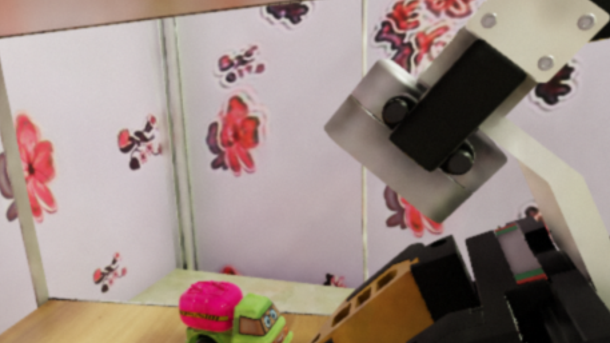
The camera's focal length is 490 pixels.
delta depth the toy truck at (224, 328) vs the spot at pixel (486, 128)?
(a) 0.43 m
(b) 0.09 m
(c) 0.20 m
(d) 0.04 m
b
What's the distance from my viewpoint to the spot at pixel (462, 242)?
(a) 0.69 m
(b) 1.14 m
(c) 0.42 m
a
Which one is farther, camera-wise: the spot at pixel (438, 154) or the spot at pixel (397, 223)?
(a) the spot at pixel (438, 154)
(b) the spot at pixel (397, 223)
b
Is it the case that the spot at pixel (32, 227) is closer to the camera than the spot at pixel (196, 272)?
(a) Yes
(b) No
a
